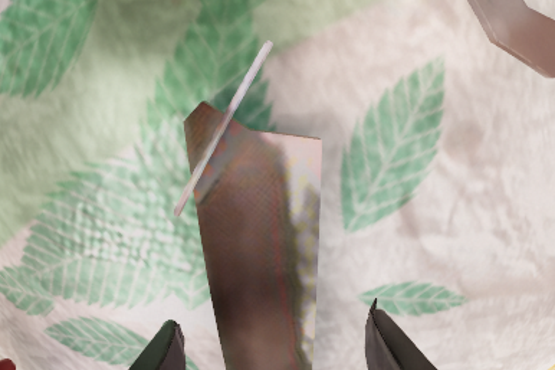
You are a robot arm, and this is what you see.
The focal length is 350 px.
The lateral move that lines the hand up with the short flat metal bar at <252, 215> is 0.005 meters to the left.
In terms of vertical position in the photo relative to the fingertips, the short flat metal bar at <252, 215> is further up.
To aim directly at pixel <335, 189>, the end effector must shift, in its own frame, up.
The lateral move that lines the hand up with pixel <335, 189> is 0.019 meters to the right.
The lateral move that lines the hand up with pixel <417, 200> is 0.046 meters to the right.
